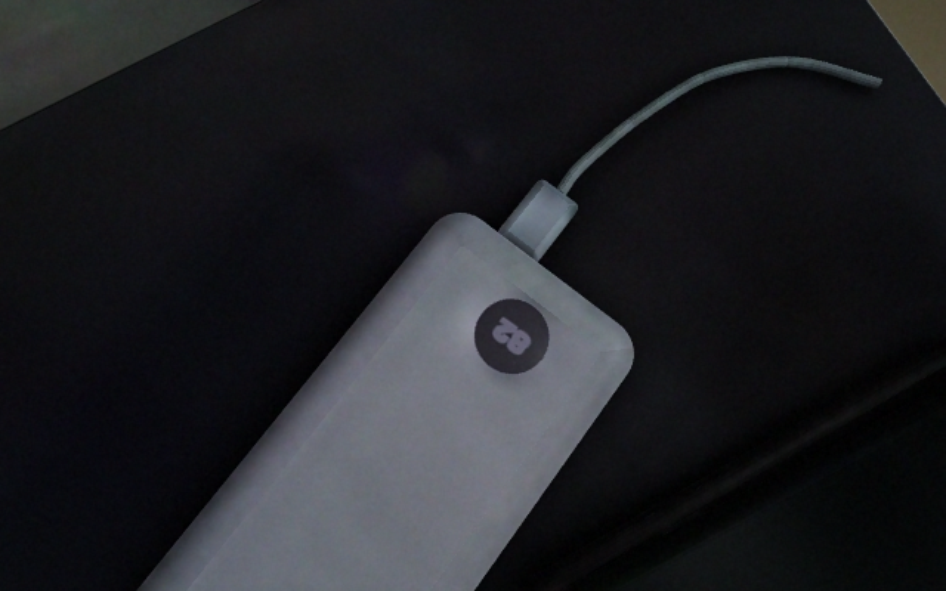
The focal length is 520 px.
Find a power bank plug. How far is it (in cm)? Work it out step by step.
Pixel: (538, 217)
Endpoints: (519, 203), (558, 234)
Apparent span = sqrt((558 - 519)^2 + (234 - 203)^2) = 50 px
Actual span: about 1.4 cm
Distance from the camera = focal length * actual span / apparent span = 520 * 1.4 / 50 = 14.6 cm
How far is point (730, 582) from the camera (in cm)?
13.5
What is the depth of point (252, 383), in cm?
15.8
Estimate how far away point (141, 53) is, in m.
0.252
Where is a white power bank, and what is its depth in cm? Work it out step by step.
Pixel: (426, 436)
Endpoints: (297, 391), (499, 555)
Apparent span = sqrt((499 - 297)^2 + (555 - 391)^2) = 260 px
Actual span: about 6.4 cm
Distance from the camera = focal length * actual span / apparent span = 520 * 6.4 / 260 = 12.8 cm
